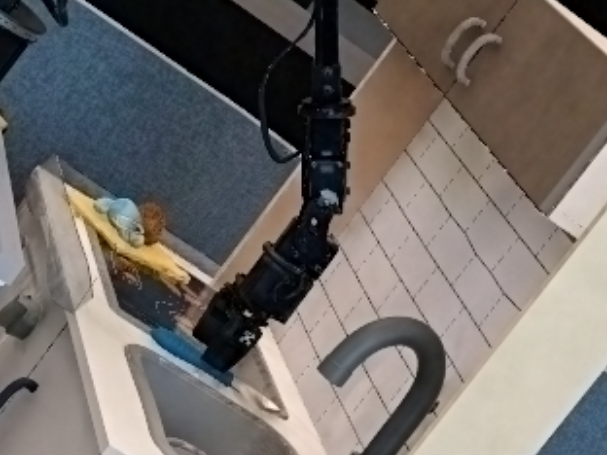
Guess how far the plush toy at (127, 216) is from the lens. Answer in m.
2.29 meters

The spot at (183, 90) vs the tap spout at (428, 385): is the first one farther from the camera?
yes

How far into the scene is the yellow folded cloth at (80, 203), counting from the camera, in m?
2.30 meters

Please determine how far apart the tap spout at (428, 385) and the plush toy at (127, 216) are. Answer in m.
0.45 meters

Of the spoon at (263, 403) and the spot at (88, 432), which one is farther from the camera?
the spoon at (263, 403)

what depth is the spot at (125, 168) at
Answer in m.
2.54 meters

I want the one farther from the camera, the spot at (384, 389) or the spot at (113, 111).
the spot at (113, 111)

